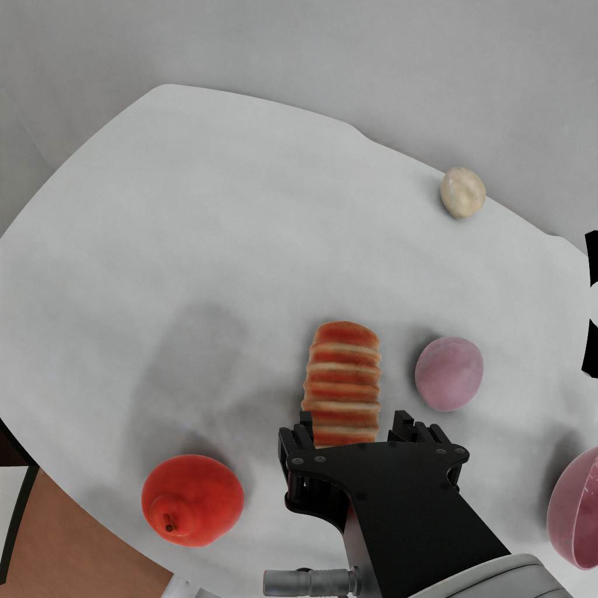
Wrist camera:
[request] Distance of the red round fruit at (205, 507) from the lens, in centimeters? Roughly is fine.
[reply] 15 centimeters.
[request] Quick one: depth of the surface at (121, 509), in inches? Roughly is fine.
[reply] The surface at (121, 509) sits about 8 inches away.
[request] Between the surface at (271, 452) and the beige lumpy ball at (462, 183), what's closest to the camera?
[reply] That's the surface at (271, 452).
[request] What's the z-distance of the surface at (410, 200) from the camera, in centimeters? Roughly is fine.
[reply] It's about 35 centimeters away.
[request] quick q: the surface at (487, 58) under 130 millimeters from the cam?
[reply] No
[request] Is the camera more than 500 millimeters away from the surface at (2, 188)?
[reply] Yes
